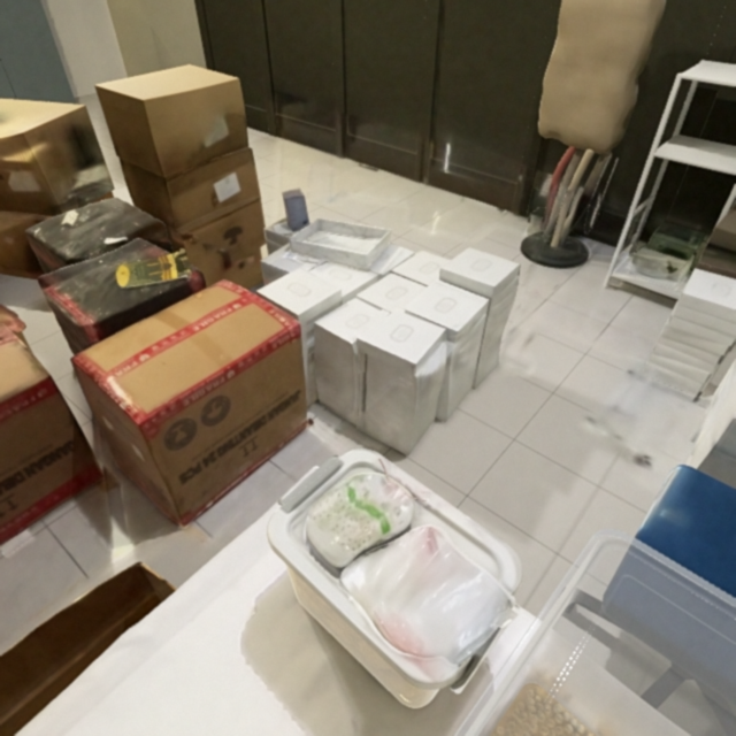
Q: i need the depth for the translucent plastic bag at (436, 598)
In m, please. Digits only.
A: 0.48
Q: Which is nearest the camera out of the upturned box lid at (366, 259) and the green printed packet at (367, 499)?
A: green printed packet
Q: Depth check: which is nearer the camera, the surface at (294, 497) or the surface at (6, 485)?
A: surface at (294, 497)
Q: I need to know which is nearer the camera, the surface at (458, 519) or the taped carton at (194, 411).
A: surface at (458, 519)
Q: closest to cam between the surface at (355, 535) and the surface at (33, 464)?
A: surface at (355, 535)
Q: Give an estimate of the distance between the taped carton at (194, 411) and the translucent plastic bag at (436, 598). In m, please. Digits only.
A: 1.04
Q: Tell me how far into the scene the surface at (426, 384) sits, measured from the camera. In m, please. Digits only.
A: 1.59
